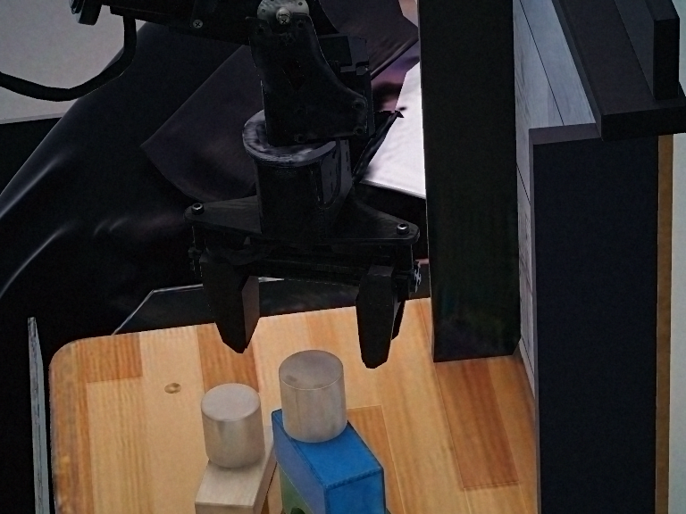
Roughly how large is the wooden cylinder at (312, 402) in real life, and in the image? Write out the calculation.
Actual span ~ 4.1 cm
Endpoints: (309, 349), (316, 442)
Apparent span = sqrt((316 - 309)**2 + (442 - 349)**2) = 93 px
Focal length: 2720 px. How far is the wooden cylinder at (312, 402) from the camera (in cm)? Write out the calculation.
Depth = focal length * actual span / apparent span = 2720 * 4.1 / 93 = 119.9 cm
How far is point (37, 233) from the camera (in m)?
1.583
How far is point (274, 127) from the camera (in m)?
1.098
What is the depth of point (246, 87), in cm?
166.9
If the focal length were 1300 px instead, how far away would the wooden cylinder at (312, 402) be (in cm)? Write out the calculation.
Depth = focal length * actual span / apparent span = 1300 * 4.1 / 93 = 57.3 cm
